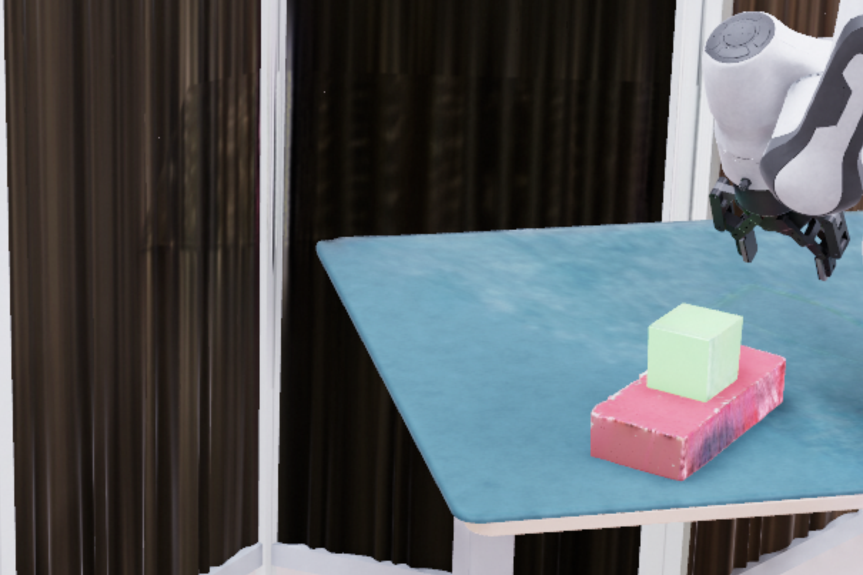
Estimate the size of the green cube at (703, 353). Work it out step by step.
Actual size ≈ 9.8 cm
Edge pixels: (647, 348), (738, 357)
Size in pixels = √((738 - 647)² + (357 - 348)²) = 91 px
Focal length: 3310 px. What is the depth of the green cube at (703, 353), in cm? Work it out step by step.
Distance = focal length · actual size / size in pixels = 3310 · 9.8 / 91 = 356.5 cm
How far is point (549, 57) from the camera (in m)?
4.043
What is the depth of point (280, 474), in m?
4.386
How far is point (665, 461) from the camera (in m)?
3.285
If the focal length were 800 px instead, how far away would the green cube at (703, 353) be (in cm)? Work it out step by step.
Distance = focal length · actual size / size in pixels = 800 · 9.8 / 91 = 86.2 cm
